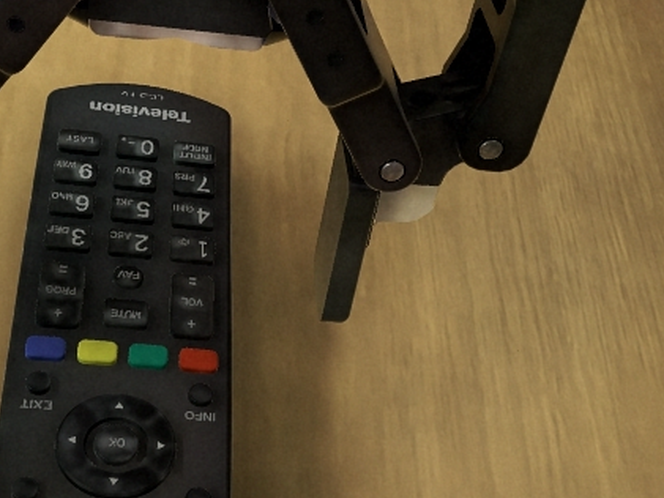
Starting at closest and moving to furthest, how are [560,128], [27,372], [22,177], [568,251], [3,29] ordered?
[3,29] < [27,372] < [22,177] < [568,251] < [560,128]

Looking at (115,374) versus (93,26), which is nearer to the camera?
(93,26)

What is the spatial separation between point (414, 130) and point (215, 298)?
0.07 metres

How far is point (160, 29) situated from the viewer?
0.20 metres

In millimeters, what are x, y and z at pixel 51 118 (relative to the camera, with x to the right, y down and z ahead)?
(-73, -34, 296)

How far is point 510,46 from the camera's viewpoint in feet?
0.68

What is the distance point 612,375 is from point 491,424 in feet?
0.13

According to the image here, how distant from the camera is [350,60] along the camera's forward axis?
0.20m

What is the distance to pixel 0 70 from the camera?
198mm

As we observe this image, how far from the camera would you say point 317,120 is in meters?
0.35

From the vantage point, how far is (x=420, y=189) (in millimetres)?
231

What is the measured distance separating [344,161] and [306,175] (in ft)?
0.33

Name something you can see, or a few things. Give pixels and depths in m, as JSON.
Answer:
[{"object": "black remote control", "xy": [100, 399], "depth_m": 0.243}]

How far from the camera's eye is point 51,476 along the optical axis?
0.759 ft

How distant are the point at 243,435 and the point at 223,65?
0.13 metres

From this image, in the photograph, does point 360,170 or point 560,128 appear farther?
point 560,128

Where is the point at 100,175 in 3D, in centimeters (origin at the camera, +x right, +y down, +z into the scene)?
(-5.8, -1.8, 28.6)

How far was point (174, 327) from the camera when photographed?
25.9 centimetres
